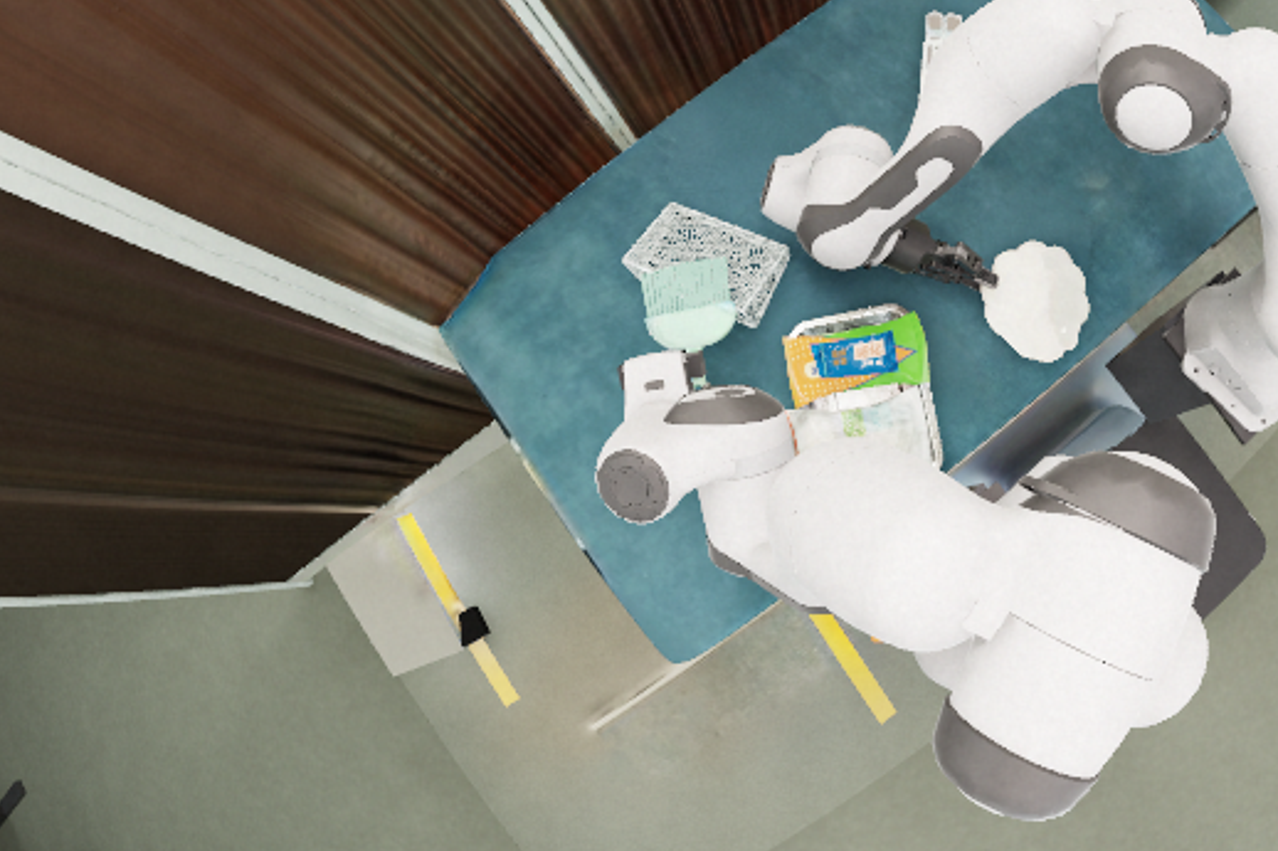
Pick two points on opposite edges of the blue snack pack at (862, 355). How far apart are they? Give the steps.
True size: about 11.1 cm
Endpoints: (814, 362), (895, 351)
Size in pixels = sqrt((895 - 814)^2 + (362 - 351)^2) = 82 px
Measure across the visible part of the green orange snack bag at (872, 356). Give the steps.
True size: about 19.6 cm
Endpoints: (790, 373), (927, 345)
Size in pixels = sqrt((927 - 790)^2 + (373 - 345)^2) = 140 px
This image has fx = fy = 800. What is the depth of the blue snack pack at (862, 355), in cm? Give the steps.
Depth = focal length * true size / size in pixels = 800 * 11.1 / 82 = 108.3 cm
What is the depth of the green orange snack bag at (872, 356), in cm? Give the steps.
Depth = focal length * true size / size in pixels = 800 * 19.6 / 140 = 112.0 cm
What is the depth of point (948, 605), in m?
0.387
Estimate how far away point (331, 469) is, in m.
1.468
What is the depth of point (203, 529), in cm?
136.7
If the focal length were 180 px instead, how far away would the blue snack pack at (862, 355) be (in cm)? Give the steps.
Depth = focal length * true size / size in pixels = 180 * 11.1 / 82 = 24.4 cm
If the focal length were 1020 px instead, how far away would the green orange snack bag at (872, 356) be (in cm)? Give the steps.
Depth = focal length * true size / size in pixels = 1020 * 19.6 / 140 = 142.8 cm
